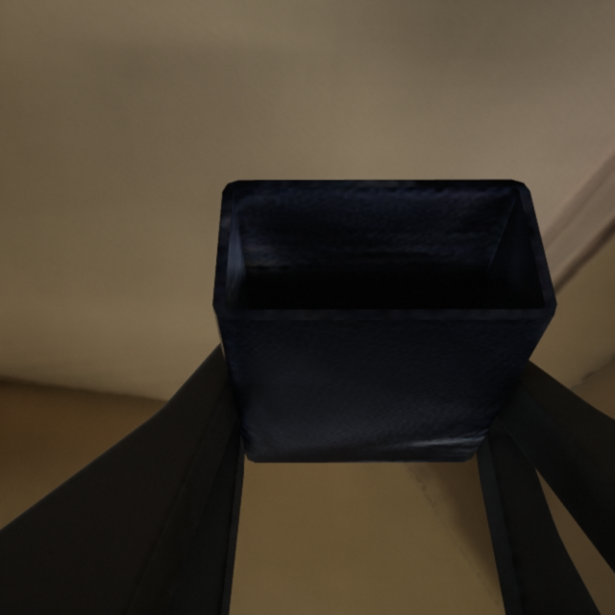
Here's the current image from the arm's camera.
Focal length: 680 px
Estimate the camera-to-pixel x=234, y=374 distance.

That's 9.5 cm.

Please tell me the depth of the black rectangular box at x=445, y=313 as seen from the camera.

About 8.3 cm from the camera.

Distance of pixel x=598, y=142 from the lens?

It's about 15.7 cm away.

